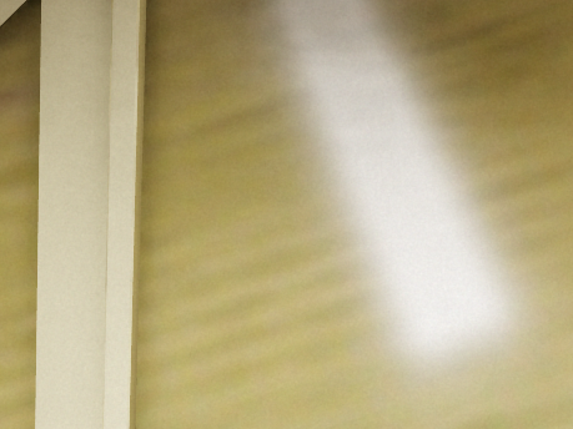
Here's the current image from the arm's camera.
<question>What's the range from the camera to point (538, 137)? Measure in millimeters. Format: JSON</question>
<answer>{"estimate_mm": 143}</answer>
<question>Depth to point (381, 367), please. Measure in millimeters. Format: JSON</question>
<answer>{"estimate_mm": 148}</answer>
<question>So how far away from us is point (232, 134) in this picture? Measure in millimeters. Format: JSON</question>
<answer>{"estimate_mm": 146}</answer>
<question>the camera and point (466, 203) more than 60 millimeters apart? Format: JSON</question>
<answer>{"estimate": true}</answer>
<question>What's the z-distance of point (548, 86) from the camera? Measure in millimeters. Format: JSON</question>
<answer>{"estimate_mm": 142}</answer>
